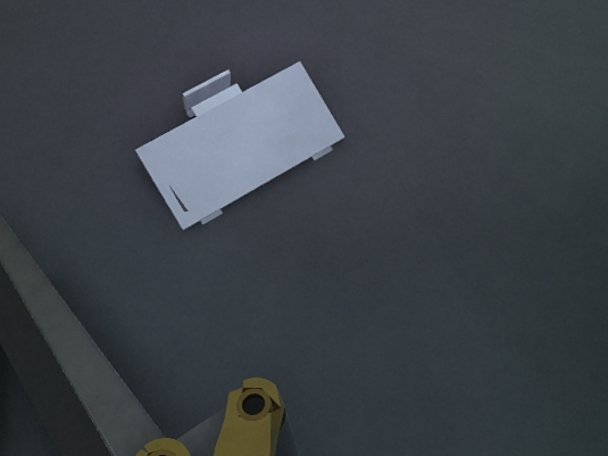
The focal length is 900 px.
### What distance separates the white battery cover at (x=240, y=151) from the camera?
0.232 metres

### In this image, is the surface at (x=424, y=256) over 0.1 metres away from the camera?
yes

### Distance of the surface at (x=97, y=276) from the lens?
0.222 metres

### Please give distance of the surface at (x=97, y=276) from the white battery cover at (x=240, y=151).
0.048 metres

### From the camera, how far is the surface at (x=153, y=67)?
0.244 metres

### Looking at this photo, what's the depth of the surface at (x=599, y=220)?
0.237 metres

